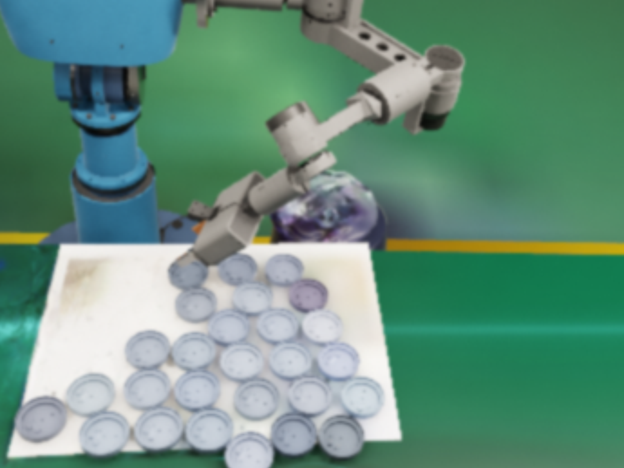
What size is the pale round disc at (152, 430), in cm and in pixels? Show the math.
Real size ≈ 6.4 cm
Edge pixels: (133, 430), (182, 430)
Size in the image = 182 - 133 = 49 px
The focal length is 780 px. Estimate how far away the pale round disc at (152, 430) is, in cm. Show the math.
Depth = focal length × real size / size in the image = 780 × 6.4 / 49 = 101.9 cm
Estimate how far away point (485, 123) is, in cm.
296.9
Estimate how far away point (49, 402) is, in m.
1.057
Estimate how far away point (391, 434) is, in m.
1.103
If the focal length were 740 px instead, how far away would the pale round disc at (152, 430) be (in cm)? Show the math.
Depth = focal length × real size / size in the image = 740 × 6.4 / 49 = 96.7 cm
